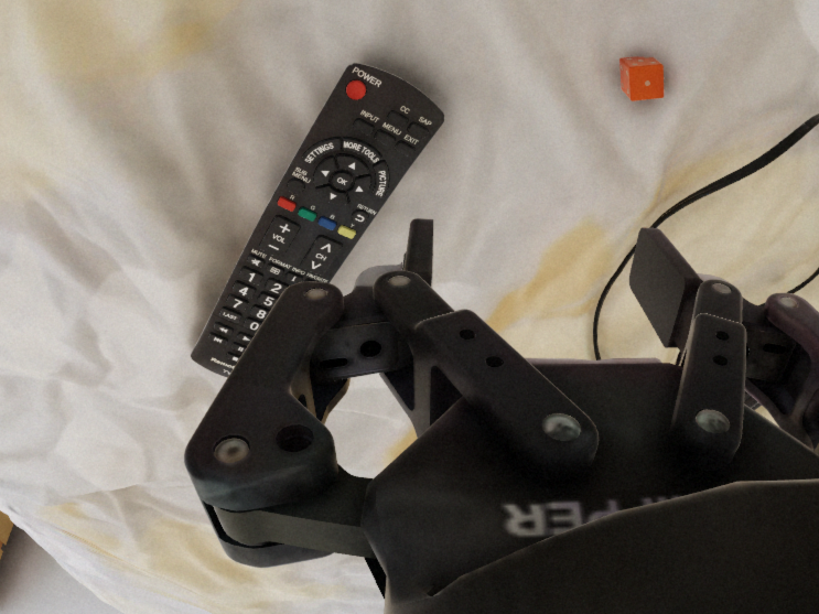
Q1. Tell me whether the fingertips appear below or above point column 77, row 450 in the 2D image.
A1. above

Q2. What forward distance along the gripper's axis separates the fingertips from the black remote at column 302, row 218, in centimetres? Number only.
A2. 6.4

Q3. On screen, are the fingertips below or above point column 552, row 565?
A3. above

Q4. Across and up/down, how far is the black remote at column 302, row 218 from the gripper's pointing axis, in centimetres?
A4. left by 9.3 / down by 1.8

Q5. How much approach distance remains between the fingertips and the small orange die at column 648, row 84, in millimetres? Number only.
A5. 67

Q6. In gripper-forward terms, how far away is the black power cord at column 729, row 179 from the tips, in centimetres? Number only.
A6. 6.2

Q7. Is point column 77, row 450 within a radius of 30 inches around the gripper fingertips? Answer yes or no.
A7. yes

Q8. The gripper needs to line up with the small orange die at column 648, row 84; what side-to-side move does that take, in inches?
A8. right by 2.3

